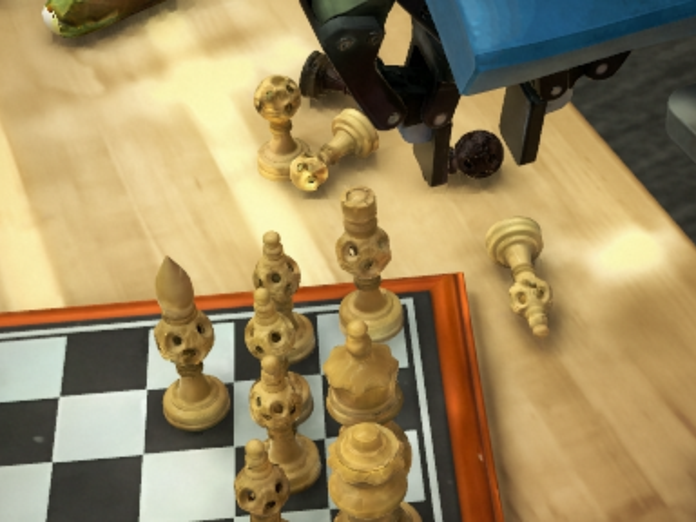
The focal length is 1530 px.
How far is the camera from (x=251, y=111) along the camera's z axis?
892 mm

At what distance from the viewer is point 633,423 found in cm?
68.7

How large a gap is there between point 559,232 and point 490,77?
0.398 meters

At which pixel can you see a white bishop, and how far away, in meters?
(196, 406), 0.669 meters

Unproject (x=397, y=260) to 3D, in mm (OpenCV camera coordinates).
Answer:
(25, 0, 783)

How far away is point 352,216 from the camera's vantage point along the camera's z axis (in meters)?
0.667

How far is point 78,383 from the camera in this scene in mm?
702

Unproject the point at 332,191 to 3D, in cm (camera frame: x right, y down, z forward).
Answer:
(-0.8, -3.8, 83.0)

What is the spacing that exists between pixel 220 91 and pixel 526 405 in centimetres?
31.1

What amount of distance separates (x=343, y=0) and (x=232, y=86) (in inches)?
16.22

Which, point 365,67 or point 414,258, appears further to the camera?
point 414,258

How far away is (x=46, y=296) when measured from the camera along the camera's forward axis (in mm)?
779

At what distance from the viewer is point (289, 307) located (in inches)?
27.16

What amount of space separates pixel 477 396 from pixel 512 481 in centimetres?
4.3

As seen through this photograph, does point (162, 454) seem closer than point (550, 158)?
Yes

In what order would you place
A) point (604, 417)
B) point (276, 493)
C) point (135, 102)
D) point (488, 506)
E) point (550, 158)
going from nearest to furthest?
point (276, 493), point (488, 506), point (604, 417), point (550, 158), point (135, 102)

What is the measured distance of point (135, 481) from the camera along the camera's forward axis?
654 millimetres

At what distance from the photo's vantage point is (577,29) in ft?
1.310
